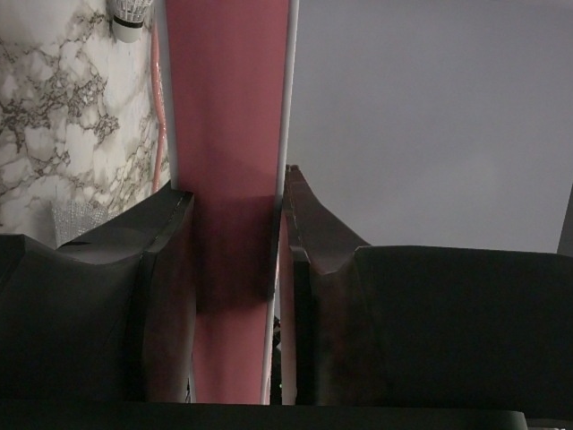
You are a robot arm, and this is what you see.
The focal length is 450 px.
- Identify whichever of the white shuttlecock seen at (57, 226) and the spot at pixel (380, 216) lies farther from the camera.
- The spot at pixel (380, 216).
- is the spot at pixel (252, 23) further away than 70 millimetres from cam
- Yes
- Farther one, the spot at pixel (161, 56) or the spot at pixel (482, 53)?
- the spot at pixel (482, 53)
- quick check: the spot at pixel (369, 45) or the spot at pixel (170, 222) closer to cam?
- The spot at pixel (170, 222) is nearer.
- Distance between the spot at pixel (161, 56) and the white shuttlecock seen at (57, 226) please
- 267 millimetres or so.
